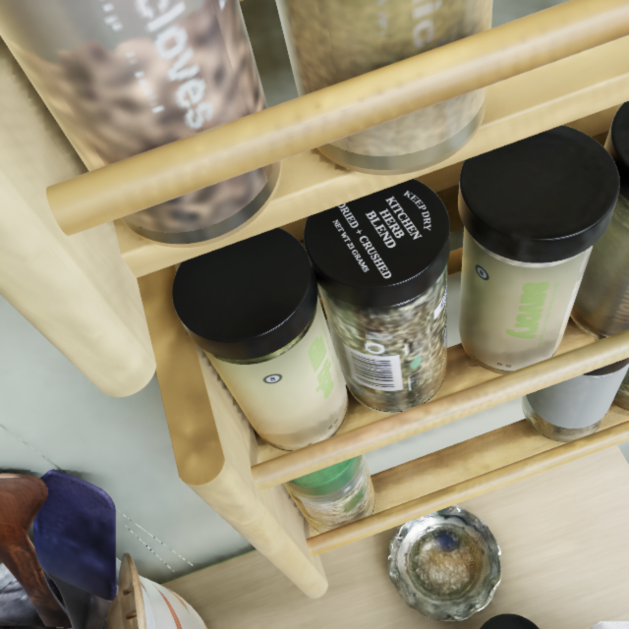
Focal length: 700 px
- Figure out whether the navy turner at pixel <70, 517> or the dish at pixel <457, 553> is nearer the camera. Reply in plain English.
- That would be the navy turner.
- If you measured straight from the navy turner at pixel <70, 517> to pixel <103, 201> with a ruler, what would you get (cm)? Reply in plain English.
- Looks like 32.2 cm.
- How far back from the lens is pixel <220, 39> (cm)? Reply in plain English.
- 12.9 cm from the camera.
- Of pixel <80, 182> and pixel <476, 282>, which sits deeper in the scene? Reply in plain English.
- Pixel <476, 282>, by depth.
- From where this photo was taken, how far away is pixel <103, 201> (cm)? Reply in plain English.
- I'd estimate 12.8 cm.
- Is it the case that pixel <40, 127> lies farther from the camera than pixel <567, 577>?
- no
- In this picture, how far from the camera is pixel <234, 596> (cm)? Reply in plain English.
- It's about 59.9 cm away.
